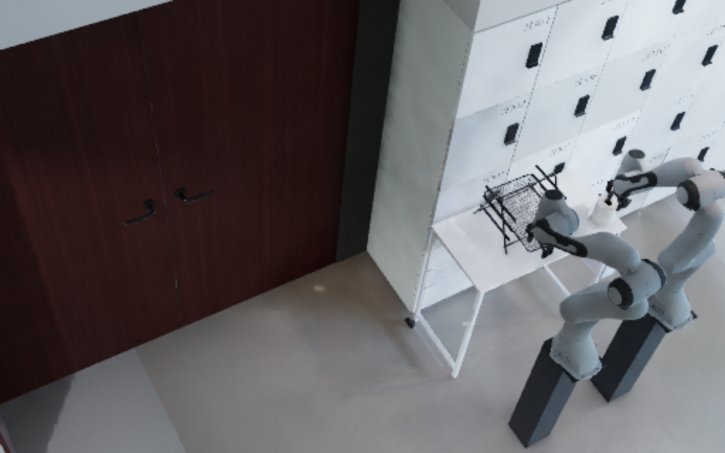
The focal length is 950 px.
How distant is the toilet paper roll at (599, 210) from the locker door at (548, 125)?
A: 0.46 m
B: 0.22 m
A
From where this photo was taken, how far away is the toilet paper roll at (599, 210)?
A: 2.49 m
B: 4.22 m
B
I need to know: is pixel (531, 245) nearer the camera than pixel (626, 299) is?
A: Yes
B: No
B
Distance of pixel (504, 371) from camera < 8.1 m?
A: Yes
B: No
A
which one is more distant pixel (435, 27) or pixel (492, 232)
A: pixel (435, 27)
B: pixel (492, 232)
B
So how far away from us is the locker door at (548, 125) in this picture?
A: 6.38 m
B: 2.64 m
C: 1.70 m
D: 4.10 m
D
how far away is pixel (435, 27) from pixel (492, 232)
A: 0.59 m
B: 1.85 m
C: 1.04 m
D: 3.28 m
C
